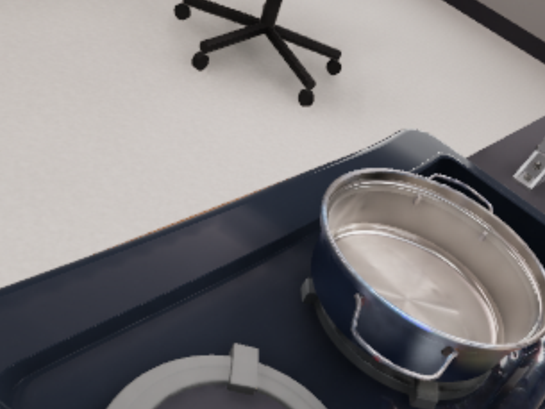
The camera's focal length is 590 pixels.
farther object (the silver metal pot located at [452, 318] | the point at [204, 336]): The silver metal pot located at [452, 318]
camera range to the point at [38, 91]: 1.631 m
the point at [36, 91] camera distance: 1.628 m
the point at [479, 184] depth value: 0.368 m
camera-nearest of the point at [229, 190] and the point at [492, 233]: The point at [492, 233]
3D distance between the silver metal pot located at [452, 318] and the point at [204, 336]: 0.106 m
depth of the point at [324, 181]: 0.306 m
